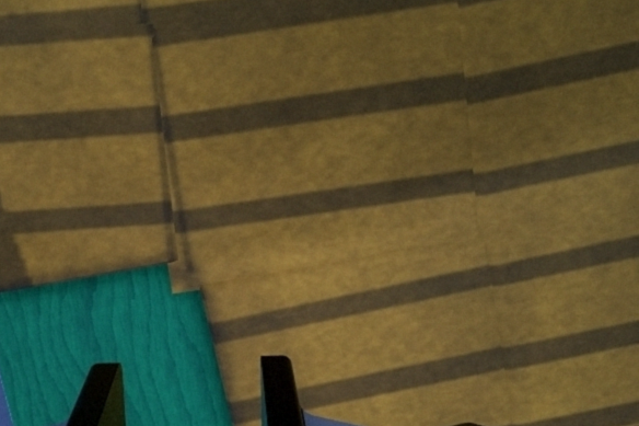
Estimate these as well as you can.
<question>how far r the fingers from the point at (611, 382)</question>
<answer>14.0 cm</answer>
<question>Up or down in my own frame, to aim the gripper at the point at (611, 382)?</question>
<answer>down</answer>
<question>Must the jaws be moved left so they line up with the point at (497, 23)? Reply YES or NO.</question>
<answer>NO</answer>
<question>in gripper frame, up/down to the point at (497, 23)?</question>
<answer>up by 7.9 cm</answer>
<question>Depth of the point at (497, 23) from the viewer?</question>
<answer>21.0 cm</answer>
